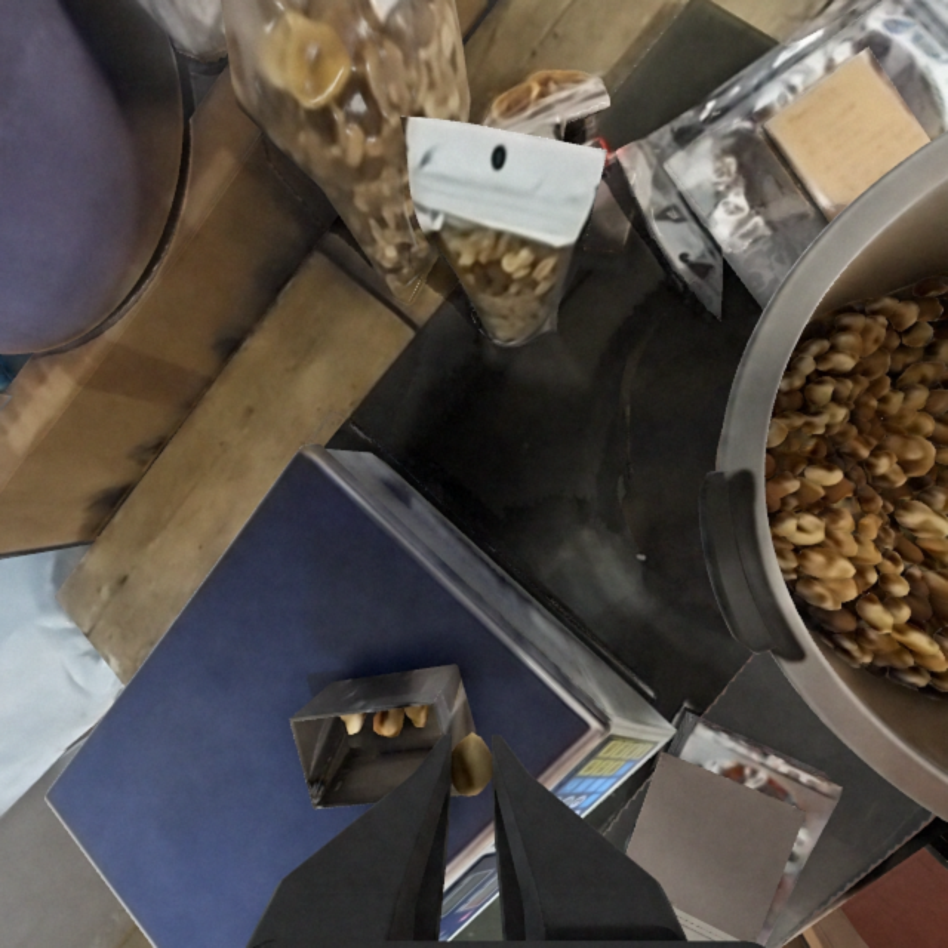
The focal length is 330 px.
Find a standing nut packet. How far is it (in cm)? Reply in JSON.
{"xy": [525, 194], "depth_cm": 16.7}
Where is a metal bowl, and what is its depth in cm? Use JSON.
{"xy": [855, 243], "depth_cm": 13.1}
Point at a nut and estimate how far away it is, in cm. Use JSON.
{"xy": [471, 763], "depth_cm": 10.8}
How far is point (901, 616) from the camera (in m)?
0.167
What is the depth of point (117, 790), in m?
0.223
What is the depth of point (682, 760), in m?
0.253
